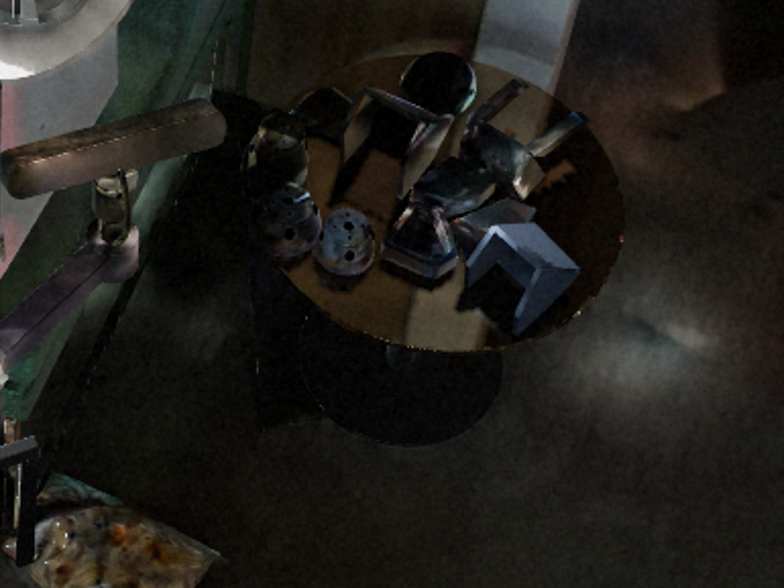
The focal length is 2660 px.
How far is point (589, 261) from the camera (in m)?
3.08
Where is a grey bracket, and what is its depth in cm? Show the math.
Pixel: (534, 257)
Opposite edges: (483, 238), (550, 304)
Span in pixels = sqrt((550 - 483)^2 + (304 - 238)^2) = 94 px
True span ≈ 10.7 cm
Depth = focal length * true span / span in pixels = 2660 * 10.7 / 94 = 302.8 cm
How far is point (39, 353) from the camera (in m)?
2.96
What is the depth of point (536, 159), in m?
3.17
